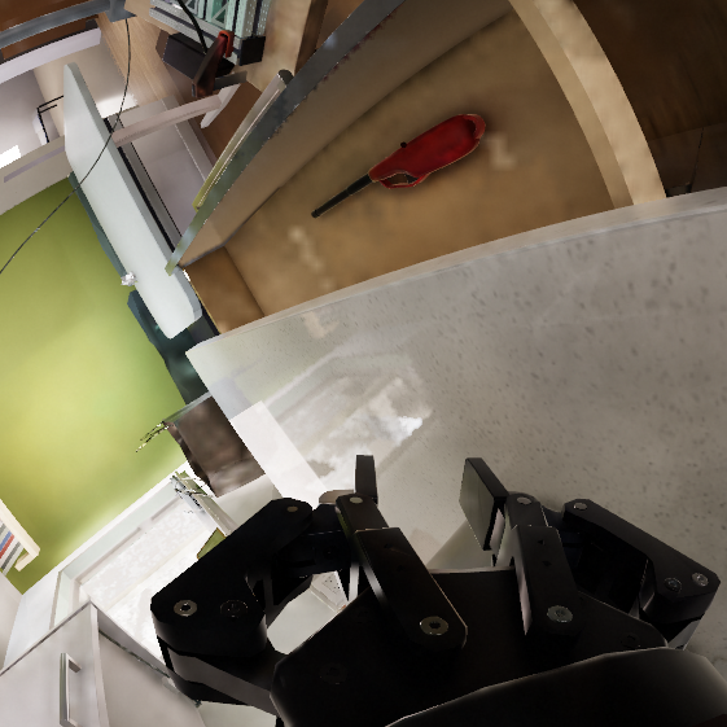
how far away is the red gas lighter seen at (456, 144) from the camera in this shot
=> The depth is 31.8cm.
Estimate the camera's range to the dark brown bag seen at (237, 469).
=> Around 103.8cm.
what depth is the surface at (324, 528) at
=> The depth is 11.1cm.
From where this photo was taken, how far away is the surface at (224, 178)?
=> Approximately 41.2cm.
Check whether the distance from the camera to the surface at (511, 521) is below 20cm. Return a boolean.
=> true
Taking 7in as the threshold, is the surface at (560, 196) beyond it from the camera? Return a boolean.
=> true
